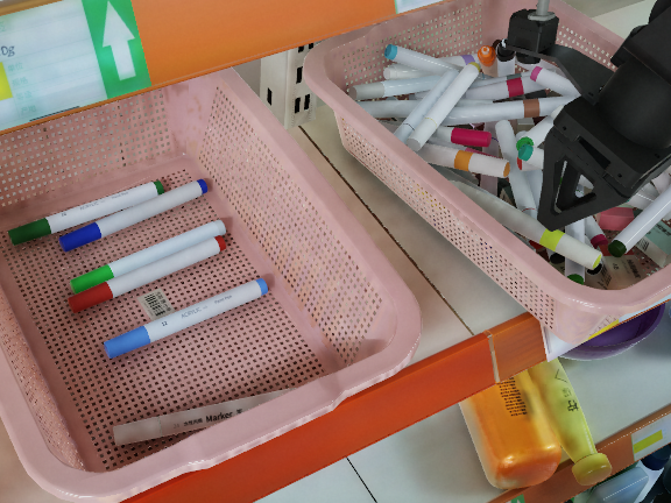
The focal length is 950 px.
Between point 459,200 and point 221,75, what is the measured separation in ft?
0.737

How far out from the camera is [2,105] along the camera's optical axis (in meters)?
0.317

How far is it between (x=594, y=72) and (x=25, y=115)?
0.425 metres

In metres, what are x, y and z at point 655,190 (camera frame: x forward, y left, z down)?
(0.778, -0.259, -0.049)

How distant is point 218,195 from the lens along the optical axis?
0.786 m

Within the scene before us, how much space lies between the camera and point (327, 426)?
64.8cm

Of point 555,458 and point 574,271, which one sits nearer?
point 574,271

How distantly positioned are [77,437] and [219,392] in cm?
10.0

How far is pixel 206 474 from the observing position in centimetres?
61.1

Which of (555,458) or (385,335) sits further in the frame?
(555,458)

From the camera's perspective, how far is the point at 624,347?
1.128 m

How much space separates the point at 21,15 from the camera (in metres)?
0.312

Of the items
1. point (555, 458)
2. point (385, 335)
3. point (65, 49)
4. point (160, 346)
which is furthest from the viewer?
point (555, 458)

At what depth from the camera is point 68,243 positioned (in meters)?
0.725

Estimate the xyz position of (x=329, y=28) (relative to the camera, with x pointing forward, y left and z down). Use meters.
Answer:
(0.371, 0.003, -0.087)

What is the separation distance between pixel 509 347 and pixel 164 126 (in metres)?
0.336

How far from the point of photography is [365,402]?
25.96 inches
